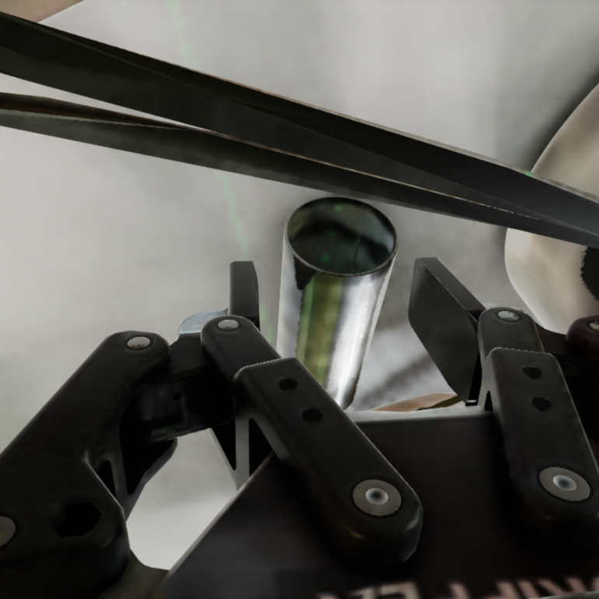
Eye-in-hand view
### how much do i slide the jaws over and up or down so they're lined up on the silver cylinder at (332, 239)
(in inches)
Just 0.1 in to the right and 0.3 in up.

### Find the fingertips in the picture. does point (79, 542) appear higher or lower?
In the picture, point (79, 542) appears lower than the fingertips.

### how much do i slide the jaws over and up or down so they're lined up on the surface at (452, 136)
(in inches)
Just 1.5 in to the right and 1.6 in up.

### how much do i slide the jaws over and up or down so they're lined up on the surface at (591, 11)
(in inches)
Just 2.7 in to the right and 2.9 in up.

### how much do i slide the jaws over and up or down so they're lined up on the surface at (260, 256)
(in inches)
Just 0.8 in to the left and 0.2 in up.

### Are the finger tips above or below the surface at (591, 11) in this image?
In the image, the finger tips are below the surface at (591, 11).

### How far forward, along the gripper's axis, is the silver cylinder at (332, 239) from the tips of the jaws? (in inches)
0.6 in or so.

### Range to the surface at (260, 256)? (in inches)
Approximately 7.1 in.

